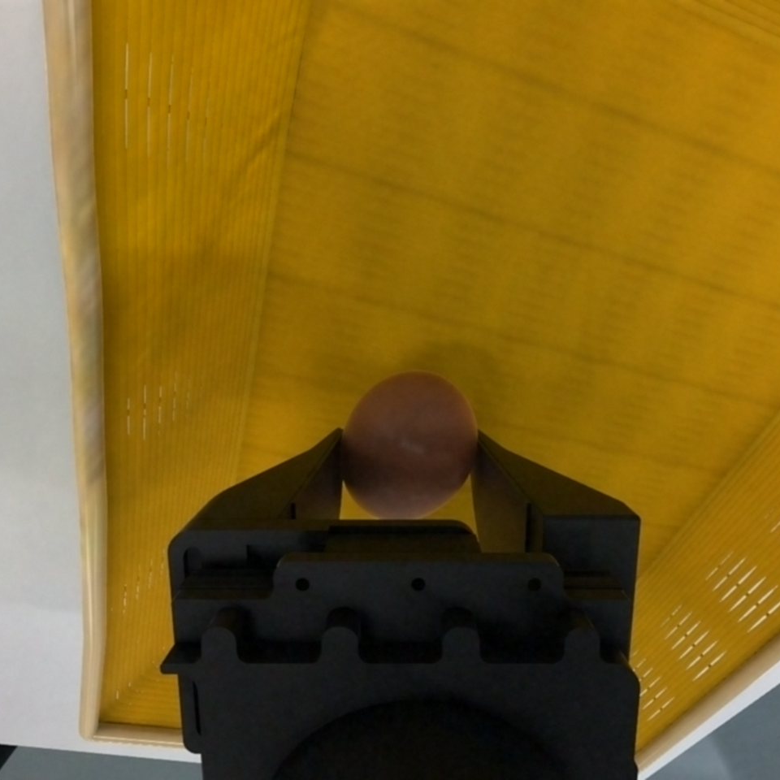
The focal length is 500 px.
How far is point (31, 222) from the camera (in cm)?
19.1
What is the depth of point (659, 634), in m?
0.302
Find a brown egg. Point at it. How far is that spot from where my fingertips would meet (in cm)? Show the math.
Where the fingertips would meet: at (408, 444), depth ≈ 18.2 cm
Brown egg: at (413, 460), depth ≈ 15.0 cm
Forward = object depth - fingertip depth = 15.0 - 18.2 = -3.2 cm
Right of the fingertips ≈ 0.1 cm
Down from the fingertips ≈ 0.1 cm
Distance = √(forward² + right² + down²) = √((-3.2)² + 0.1² + 0.1²) = 3.2 cm
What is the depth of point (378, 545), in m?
0.095
